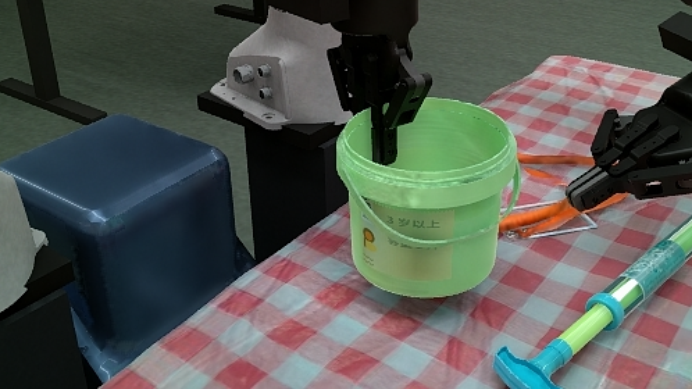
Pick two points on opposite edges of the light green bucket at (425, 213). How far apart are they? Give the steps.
Physical size ≈ 14.4 cm
Edges: (350, 212), (520, 182)
Size in the image = √((520 - 350)² + (212 - 182)²) = 173 px
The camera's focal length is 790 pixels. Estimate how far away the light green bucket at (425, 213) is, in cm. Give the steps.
Distance = focal length × physical size / size in the image = 790 × 14.4 / 173 = 65.8 cm
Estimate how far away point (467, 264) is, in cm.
63.4
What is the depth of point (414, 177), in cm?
58.5
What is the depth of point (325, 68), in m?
0.963
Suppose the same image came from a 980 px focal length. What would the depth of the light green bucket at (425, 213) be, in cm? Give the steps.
Distance = focal length × physical size / size in the image = 980 × 14.4 / 173 = 81.6 cm
